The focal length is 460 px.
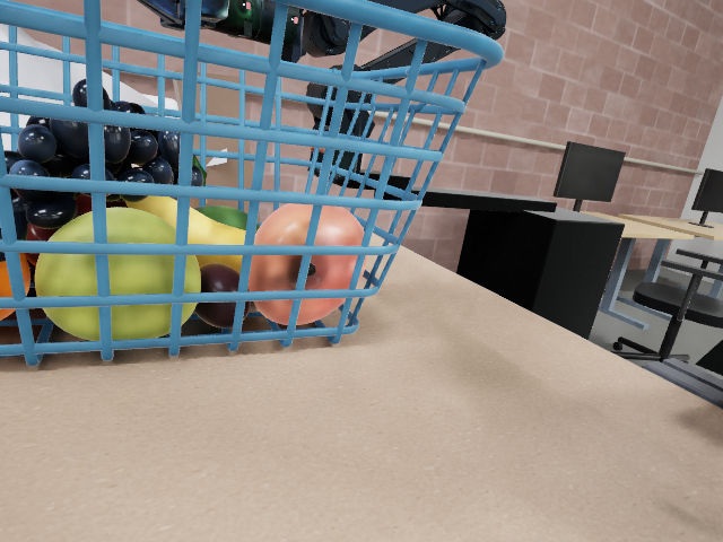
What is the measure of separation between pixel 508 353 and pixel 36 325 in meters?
0.288

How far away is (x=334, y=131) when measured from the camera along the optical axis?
0.657ft

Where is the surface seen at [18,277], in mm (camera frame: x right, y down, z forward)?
(-139, 3, 185)

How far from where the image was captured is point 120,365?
228mm

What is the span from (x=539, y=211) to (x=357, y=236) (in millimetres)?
737

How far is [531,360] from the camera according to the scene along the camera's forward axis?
0.305 m

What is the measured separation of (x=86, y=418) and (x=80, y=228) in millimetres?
83

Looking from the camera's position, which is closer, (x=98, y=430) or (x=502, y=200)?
(x=98, y=430)

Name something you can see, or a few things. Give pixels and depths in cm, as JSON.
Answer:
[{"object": "blue plastic basket", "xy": [275, 69], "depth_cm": 17.7}]

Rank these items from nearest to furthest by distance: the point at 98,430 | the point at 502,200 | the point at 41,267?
1. the point at 98,430
2. the point at 41,267
3. the point at 502,200

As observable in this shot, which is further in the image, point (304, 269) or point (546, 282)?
point (546, 282)

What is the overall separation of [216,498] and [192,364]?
9.4cm

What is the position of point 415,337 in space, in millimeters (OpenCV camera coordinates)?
(37, 46, 314)

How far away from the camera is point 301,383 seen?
237 mm

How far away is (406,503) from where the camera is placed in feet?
0.556

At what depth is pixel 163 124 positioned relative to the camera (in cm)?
17.2

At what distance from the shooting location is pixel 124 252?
194 mm

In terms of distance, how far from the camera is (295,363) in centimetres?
25.6
